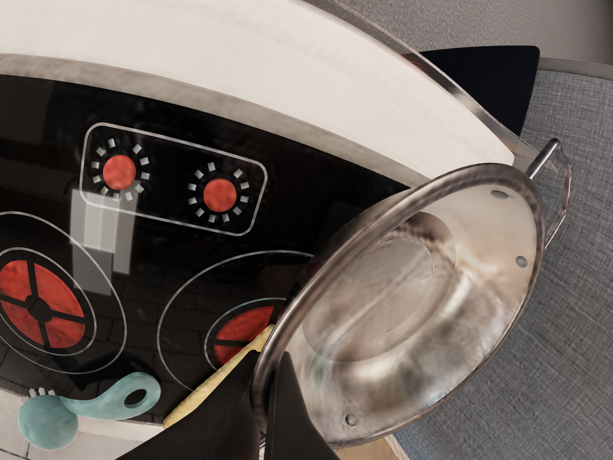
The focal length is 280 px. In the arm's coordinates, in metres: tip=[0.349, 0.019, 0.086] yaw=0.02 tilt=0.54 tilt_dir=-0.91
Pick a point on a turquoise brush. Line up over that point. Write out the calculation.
Turquoise brush: pixel (55, 427)
Going straight down, the gripper lands at: (239, 266)
Offset right in the image ≈ -0.120 m
Offset up in the image ≈ -0.067 m
Image right, in the arm's axes = (cos(yaw), sin(yaw)) = (cos(0.02), sin(0.02)) = (1.000, 0.020)
Image up, in the arm's axes = (-sin(yaw), cos(yaw)) = (-0.020, 1.000)
Move = offset right * image right + offset up * image up = -0.120 * (1.000, 0.020) + (-0.067) * (-0.020, 1.000) = (-0.119, -0.069) m
New position = tip + move = (0.349, 0.019) + (-0.119, -0.069) = (0.230, -0.050) m
Distance to move = sqrt((-0.119)^2 + (-0.069)^2) = 0.138 m
Lined up before moving (within 0.02 m)? 0.138 >= 0.02, so no
